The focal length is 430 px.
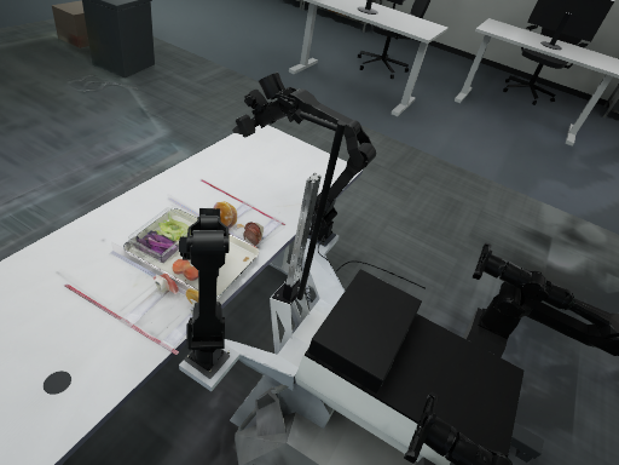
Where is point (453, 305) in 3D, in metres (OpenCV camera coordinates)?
(0.826, 0.418, 2.452)

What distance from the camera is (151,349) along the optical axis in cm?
112.8

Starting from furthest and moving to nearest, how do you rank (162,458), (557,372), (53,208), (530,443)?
1. (53,208)
2. (557,372)
3. (530,443)
4. (162,458)

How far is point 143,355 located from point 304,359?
418 millimetres

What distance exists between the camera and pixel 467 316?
2.408 meters

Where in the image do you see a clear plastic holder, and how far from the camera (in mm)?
[129, 321], 1172 mm

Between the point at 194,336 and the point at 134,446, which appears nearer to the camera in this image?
the point at 194,336

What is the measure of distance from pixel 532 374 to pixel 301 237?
173.8cm

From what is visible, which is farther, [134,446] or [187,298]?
[134,446]

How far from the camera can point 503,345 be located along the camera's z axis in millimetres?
1309

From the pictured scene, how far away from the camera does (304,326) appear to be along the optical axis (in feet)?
4.393

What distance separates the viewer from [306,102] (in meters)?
1.232

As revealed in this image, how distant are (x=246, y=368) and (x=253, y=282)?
51.4cm

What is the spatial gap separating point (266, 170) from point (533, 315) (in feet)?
3.712

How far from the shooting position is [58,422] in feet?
3.152

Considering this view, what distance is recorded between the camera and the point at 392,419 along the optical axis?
1080 millimetres

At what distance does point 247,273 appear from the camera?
4.521 feet

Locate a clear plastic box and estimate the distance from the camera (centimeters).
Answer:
[155,225], 143.6 centimeters

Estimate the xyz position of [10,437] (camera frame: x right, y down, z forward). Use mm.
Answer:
(-643, 440, 922)
